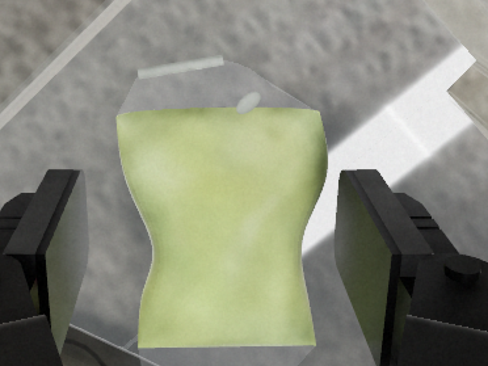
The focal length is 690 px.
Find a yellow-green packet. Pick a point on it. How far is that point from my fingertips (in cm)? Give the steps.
Where the fingertips would meet: at (211, 218), depth ≈ 14.1 cm
Yellow-green packet: at (240, 192), depth ≈ 13.6 cm
Forward = object depth - fingertip depth = 13.6 - 14.1 = -0.5 cm
Right of the fingertips ≈ 0.6 cm
Down from the fingertips ≈ -0.6 cm
Total distance = √(forward² + right² + down²) = √((-0.5)² + 0.6² + (-0.6)²) = 1.0 cm
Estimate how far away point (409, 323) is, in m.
0.079
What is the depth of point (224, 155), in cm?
13.7
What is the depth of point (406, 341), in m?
0.076
